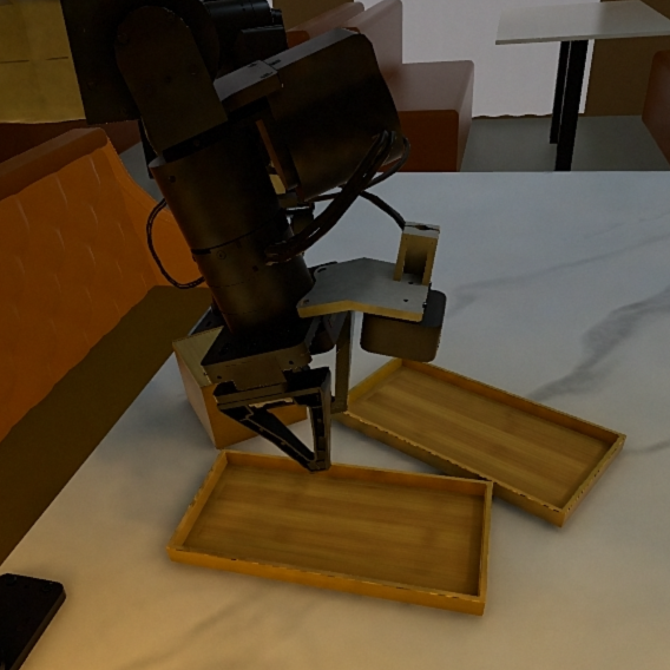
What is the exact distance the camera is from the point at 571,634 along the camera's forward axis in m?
0.509

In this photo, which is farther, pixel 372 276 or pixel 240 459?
pixel 240 459

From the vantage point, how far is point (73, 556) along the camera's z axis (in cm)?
59.6

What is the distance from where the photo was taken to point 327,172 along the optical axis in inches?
13.71

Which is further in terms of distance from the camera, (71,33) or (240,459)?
(240,459)

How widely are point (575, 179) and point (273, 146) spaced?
4.058 feet

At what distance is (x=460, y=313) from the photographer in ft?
3.160

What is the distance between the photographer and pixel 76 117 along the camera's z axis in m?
0.299

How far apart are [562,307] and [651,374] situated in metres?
0.186

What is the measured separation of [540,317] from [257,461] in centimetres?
47.3

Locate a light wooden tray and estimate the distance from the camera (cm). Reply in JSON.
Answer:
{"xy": [326, 539], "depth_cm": 59.4}

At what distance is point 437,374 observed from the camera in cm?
80.9

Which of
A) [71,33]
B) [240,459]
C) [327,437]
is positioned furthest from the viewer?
[240,459]

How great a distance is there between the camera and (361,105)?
33.8cm

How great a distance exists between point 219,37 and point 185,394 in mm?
411

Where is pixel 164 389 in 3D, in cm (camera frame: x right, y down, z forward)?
(-21.9, 7.0, 83.2)

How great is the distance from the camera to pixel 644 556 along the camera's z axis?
57.2cm

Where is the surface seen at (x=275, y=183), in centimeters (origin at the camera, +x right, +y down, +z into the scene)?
(-5.1, -12.8, 56.7)
